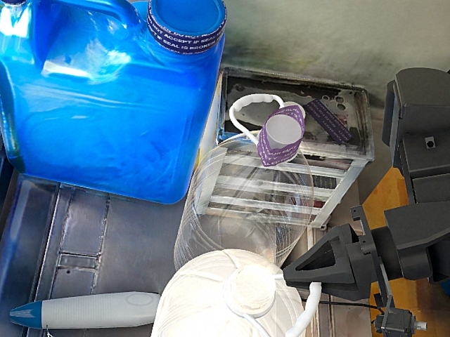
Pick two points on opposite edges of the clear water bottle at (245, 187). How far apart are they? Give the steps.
Real span ≈ 17.7 cm
Endpoints: (193, 174), (312, 205)
Apparent span = √((312 - 193)² + (205 - 174)²) = 123 px
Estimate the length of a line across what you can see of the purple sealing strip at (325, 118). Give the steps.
Real span ≈ 9.5 cm
Endpoints: (310, 102), (346, 141)
Apparent span = √((346 - 310)² + (141 - 102)²) = 53 px
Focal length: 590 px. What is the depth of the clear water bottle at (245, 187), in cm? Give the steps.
Distance from the camera = focal length × real span / apparent span = 590 × 17.7 / 123 = 84.9 cm
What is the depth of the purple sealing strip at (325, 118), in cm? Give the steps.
Distance from the camera = focal length × real span / apparent span = 590 × 9.5 / 53 = 105.8 cm
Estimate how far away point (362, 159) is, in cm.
96.6
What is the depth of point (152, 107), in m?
0.87
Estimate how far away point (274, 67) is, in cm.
104.7
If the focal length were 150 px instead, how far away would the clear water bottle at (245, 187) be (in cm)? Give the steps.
Distance from the camera = focal length × real span / apparent span = 150 × 17.7 / 123 = 21.6 cm
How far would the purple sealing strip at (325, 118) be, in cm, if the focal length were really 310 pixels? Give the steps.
Distance from the camera = focal length × real span / apparent span = 310 × 9.5 / 53 = 55.6 cm
